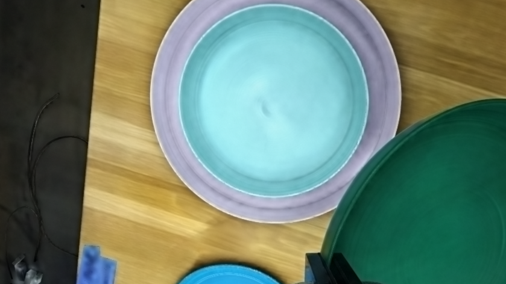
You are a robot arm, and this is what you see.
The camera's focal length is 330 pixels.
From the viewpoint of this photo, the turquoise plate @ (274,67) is 12.9 inches away.
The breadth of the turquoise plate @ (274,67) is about 7.4 inches.
